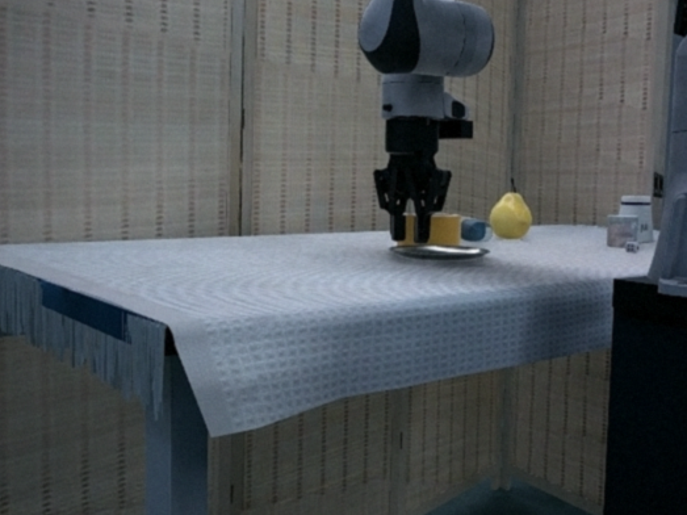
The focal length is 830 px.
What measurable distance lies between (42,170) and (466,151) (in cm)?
111.6

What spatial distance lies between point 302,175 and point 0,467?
30.17 inches

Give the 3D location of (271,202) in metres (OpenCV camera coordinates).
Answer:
(-0.142, -0.107, 1.640)

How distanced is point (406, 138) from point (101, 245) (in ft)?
1.59

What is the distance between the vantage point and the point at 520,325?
0.84 m

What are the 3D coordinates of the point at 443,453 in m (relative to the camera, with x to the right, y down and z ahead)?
(0.256, 0.503, 2.128)

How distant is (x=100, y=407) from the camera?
1.42 metres

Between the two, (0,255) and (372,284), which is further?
(0,255)

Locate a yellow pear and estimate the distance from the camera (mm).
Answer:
(507, 213), 1498 mm

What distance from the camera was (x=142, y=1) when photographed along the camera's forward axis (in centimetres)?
141.5

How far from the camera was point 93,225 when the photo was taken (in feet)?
4.54

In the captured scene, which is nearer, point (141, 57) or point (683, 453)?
point (683, 453)

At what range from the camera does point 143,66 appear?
4.676ft

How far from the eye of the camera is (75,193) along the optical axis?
4.450ft

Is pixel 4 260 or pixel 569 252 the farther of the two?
pixel 569 252

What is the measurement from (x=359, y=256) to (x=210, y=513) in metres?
0.72

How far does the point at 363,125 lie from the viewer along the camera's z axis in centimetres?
178.8

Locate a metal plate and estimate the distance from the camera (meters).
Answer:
(448, 255), 1.071 meters

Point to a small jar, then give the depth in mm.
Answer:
[623, 231], 1372 mm

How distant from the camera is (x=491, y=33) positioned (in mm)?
1052
